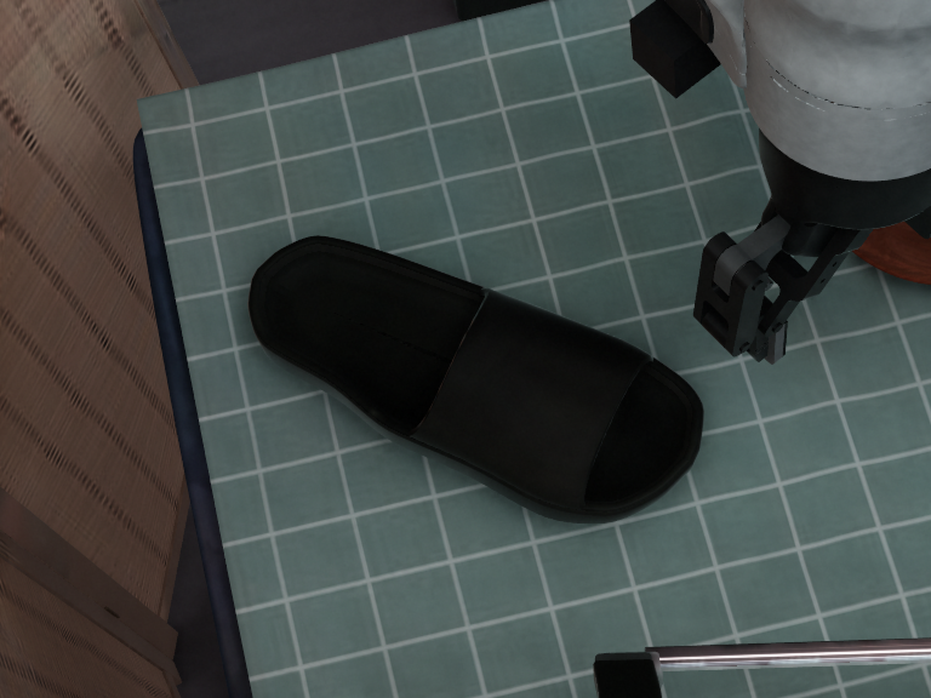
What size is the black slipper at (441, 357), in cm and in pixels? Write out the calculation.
Actual span ≈ 27.1 cm
Edges: (259, 267), (682, 477)
Span in the image = √((682 − 259)² + (477 − 267)²) = 472 px
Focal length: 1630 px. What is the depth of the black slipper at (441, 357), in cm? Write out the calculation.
Distance from the camera = focal length × actual span ÷ span in the image = 1630 × 27.1 ÷ 472 = 93.6 cm
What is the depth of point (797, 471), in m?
0.921
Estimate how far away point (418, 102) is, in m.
1.016
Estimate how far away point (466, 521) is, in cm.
92.3
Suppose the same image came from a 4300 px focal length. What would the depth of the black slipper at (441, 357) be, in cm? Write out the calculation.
Distance from the camera = focal length × actual span ÷ span in the image = 4300 × 27.1 ÷ 472 = 246.9 cm
